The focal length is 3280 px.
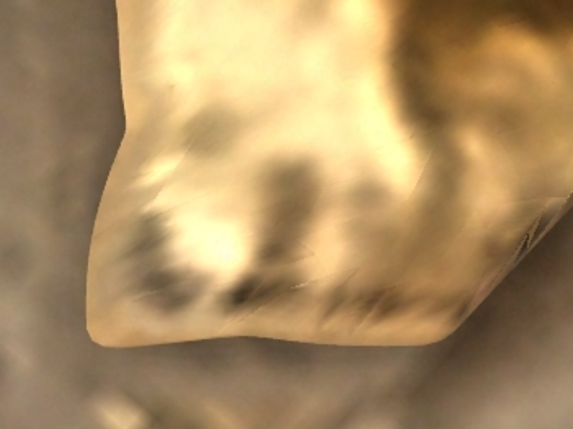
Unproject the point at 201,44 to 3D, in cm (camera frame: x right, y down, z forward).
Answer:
(-0.8, -1.5, 29.9)

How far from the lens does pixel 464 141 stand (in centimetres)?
28.5

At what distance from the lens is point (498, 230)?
0.286 m

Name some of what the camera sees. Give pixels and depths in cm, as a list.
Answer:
- golden-brown flake (386, 25): 29.2 cm

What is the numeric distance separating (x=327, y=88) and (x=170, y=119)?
17 mm

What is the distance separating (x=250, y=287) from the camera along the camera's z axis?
11.37 inches

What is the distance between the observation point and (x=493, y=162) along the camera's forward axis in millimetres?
285

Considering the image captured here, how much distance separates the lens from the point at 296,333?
0.292m

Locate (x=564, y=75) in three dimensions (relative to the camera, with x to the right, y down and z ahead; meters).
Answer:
(0.024, -0.012, 0.287)

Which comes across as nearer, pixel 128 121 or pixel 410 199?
pixel 410 199

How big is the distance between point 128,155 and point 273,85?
1.7 centimetres

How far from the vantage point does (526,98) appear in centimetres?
28.6

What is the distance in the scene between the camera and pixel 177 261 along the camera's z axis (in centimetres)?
29.2

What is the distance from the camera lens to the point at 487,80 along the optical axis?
287mm
